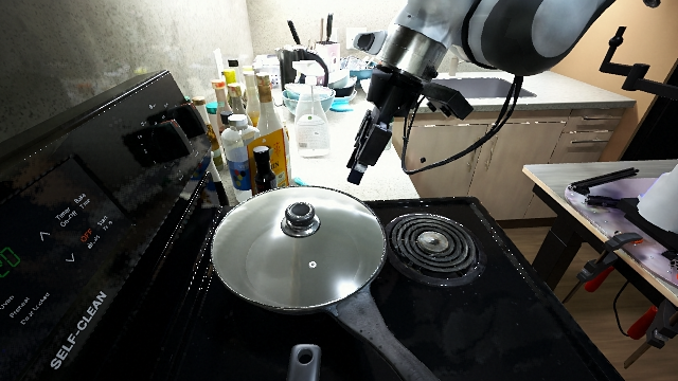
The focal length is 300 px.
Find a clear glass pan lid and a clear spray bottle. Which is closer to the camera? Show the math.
Clear glass pan lid: at (336, 248), depth ≈ 42.4 cm
Clear spray bottle: at (313, 119), depth ≈ 89.1 cm
Compare the depths: 42.4 < 89.1
Closer to the camera: clear glass pan lid
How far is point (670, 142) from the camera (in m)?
1.47
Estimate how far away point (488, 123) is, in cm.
147.4
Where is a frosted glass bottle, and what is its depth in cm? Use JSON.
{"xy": [269, 119], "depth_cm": 71.6}
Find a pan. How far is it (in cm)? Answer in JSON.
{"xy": [370, 319], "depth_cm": 35.6}
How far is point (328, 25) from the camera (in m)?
1.42
